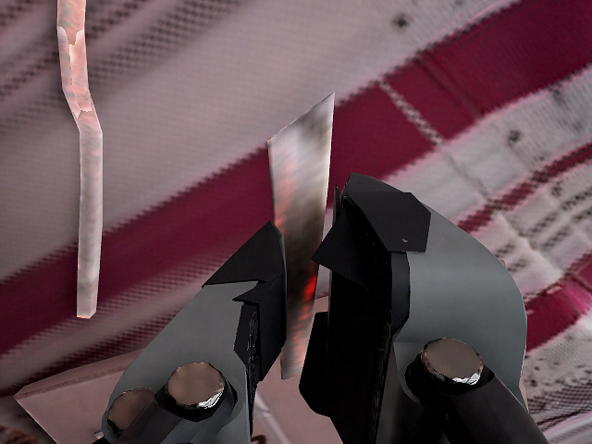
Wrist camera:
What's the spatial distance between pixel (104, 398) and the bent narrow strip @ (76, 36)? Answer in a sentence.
The straight-line distance between pixel (104, 398) and the bent narrow strip @ (76, 36) is 131 mm.
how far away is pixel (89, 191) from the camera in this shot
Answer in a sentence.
The depth at pixel (89, 191) is 161 mm.
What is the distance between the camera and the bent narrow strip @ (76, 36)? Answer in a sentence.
The distance from the camera to the bent narrow strip @ (76, 36) is 134 mm.
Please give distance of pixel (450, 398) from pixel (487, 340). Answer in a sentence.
The distance from pixel (450, 398) to pixel (487, 340) is 17 mm.
